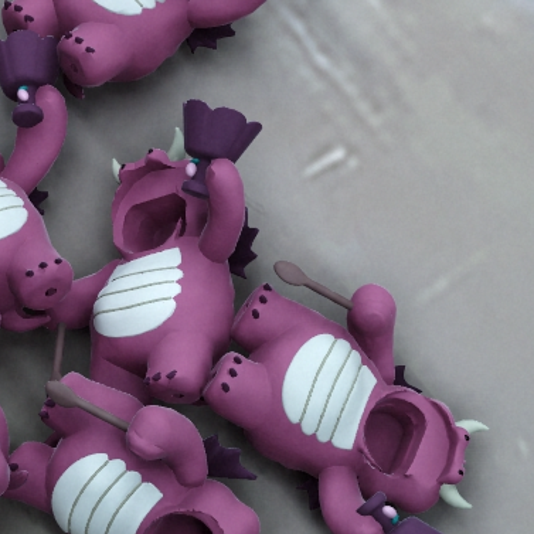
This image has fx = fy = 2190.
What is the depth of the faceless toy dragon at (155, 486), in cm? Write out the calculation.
True size ~ 6.8 cm
Edges: (36, 441), (260, 526)
Apparent size = sqrt((260 - 36)**2 + (526 - 441)**2) = 240 px
Depth = focal length * true size / apparent size = 2190 * 6.8 / 240 = 62.0 cm
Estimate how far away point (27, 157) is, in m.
0.635
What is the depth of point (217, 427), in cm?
63.3
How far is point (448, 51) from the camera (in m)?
0.670
